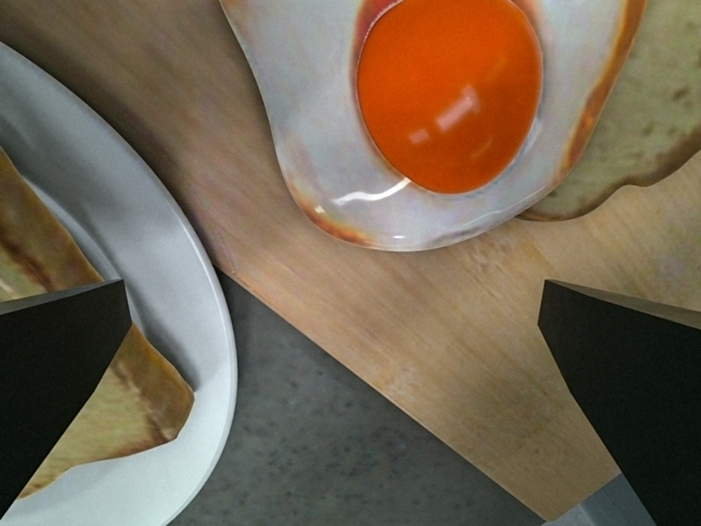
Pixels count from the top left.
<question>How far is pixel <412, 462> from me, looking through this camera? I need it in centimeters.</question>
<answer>17.7cm</answer>
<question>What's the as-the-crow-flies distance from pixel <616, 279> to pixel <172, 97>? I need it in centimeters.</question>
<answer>14.6cm</answer>
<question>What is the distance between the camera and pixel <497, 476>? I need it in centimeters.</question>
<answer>16.1cm</answer>
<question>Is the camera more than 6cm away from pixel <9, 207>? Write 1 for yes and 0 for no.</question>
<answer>1</answer>
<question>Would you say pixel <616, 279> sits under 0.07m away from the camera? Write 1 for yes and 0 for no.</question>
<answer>0</answer>
